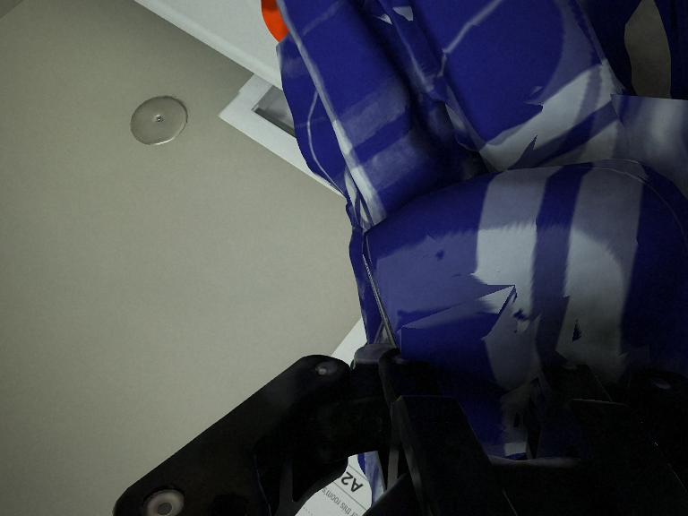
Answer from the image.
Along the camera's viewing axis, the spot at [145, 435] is 71cm out.
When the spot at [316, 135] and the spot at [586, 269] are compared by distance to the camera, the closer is the spot at [586, 269].
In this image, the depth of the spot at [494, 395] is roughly 13cm.
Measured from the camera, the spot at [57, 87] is 98cm away.
